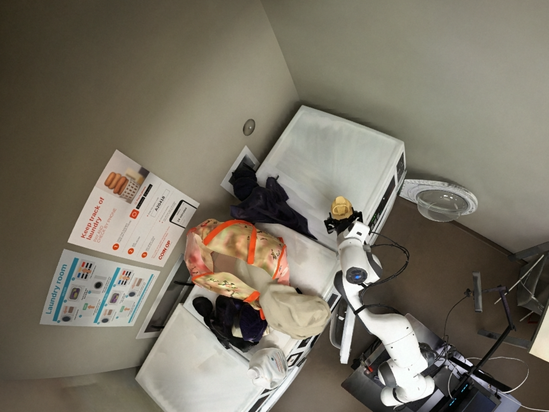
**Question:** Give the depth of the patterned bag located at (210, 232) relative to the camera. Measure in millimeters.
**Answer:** 1080

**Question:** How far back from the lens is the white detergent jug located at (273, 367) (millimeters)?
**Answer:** 944

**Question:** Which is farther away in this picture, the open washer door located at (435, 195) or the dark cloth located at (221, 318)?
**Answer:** open washer door

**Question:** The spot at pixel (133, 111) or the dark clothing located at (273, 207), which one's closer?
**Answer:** spot at pixel (133, 111)

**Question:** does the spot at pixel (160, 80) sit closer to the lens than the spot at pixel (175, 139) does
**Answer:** yes

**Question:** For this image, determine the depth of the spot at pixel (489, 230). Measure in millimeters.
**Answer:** 1682

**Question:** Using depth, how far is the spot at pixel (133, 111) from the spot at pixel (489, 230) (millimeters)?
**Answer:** 2530

